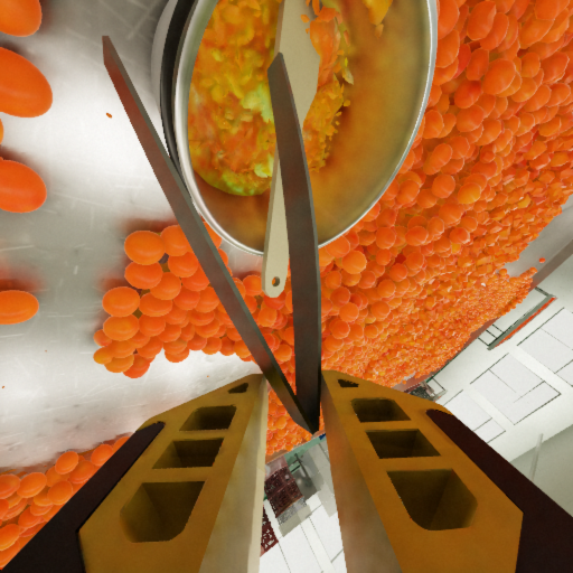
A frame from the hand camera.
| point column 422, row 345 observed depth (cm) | 109.3 |
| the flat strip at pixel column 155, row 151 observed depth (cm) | 6.5 |
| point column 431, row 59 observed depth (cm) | 14.7 |
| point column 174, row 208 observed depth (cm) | 7.3 |
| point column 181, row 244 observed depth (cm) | 24.0 |
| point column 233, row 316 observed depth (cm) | 7.9 |
